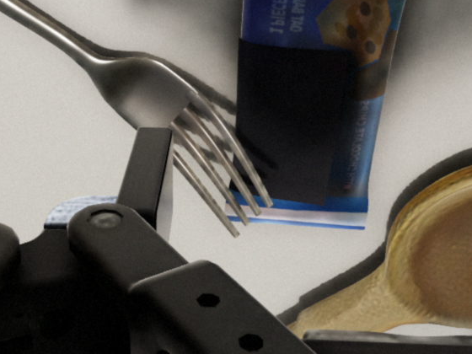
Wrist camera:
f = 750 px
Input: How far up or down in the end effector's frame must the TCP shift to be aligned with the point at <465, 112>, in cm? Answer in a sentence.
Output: In the end effector's frame, the vertical correction needed to align with the point at <465, 112> is 1.9 cm down.
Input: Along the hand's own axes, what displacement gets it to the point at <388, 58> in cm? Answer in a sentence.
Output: Go 2.1 cm to the right, 0.3 cm up and 5.7 cm forward.
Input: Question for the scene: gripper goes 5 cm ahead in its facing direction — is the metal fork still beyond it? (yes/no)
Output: Yes
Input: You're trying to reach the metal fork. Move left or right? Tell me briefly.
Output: Left, judging by the image.
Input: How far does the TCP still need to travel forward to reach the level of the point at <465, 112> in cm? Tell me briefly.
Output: Approximately 7.0 cm.
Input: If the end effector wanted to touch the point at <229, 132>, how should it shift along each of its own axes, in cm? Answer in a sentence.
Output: Measured from the fingertips in the gripper's frame, the point at <229, 132> lies 2.5 cm to the left, 2.2 cm down and 5.8 cm forward.
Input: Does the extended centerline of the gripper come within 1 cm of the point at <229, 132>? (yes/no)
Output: No
